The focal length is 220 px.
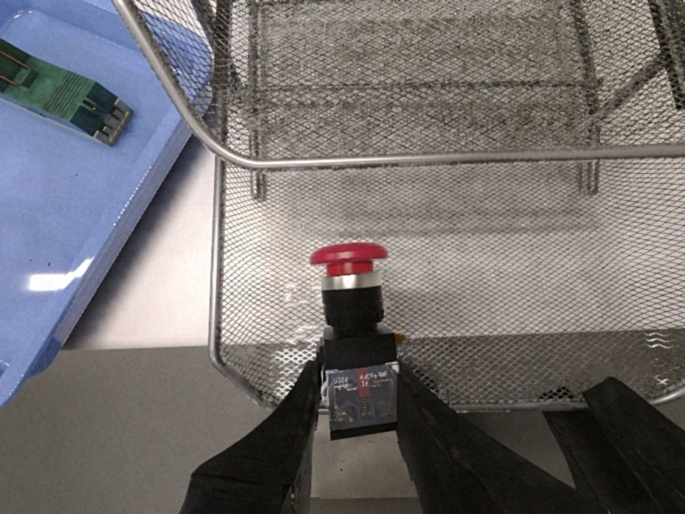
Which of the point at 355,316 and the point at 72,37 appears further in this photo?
the point at 72,37

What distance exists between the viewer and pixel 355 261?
0.313 feet

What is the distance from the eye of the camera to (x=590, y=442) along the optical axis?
0.13 m

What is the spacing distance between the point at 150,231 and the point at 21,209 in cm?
11.1

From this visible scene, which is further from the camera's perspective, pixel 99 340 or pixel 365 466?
pixel 365 466

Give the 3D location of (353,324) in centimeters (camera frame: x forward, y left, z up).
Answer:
(9.1, -0.5, -2.8)

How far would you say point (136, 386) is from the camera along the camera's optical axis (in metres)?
0.91

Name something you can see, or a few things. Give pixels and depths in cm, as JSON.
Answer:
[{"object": "silver mesh rack", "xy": [664, 21], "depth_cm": 13.1}]

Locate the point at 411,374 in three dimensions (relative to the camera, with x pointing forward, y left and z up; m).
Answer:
(0.090, -0.028, -0.048)

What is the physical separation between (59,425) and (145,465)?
1.293 ft

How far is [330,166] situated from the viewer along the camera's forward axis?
0.09 m

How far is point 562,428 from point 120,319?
32.7 cm

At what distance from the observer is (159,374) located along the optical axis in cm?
91.2

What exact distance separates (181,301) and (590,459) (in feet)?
0.97

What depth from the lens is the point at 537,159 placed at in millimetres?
86

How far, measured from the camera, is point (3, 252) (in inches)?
7.21

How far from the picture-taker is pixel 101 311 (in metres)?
0.18

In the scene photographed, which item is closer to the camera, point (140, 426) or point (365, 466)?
point (365, 466)
